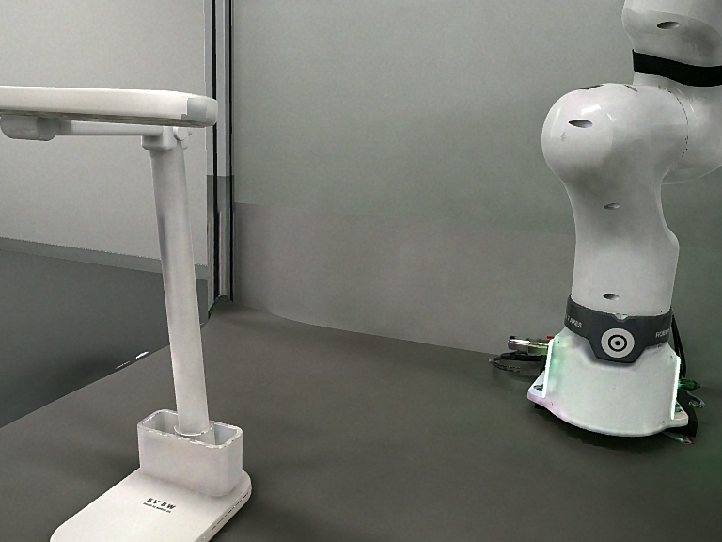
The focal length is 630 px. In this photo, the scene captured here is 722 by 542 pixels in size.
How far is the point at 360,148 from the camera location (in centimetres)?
104.1

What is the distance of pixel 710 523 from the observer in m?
0.607

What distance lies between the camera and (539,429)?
77.4 cm

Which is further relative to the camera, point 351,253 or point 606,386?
point 351,253

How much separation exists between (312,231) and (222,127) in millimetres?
237

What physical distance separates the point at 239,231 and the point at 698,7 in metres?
0.800

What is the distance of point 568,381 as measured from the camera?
75.3 centimetres

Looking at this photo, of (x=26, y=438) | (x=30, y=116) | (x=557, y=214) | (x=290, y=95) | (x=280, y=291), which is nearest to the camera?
(x=30, y=116)

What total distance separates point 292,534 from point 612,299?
0.424 m

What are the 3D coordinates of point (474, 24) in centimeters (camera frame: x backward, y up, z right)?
(-93.8, 36.7, 16.9)

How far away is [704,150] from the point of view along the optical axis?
68.1 cm

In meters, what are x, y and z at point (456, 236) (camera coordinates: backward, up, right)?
(-1.019, 0.056, 0.155)

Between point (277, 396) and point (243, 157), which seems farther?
point (243, 157)

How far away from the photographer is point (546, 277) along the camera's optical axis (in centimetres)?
98.3

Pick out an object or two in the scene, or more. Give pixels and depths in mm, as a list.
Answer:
- white desk lamp (158, 498): 582 mm

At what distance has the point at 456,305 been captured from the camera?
41.12 inches

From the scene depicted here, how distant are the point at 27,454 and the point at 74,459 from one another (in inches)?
2.10

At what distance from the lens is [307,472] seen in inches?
26.04
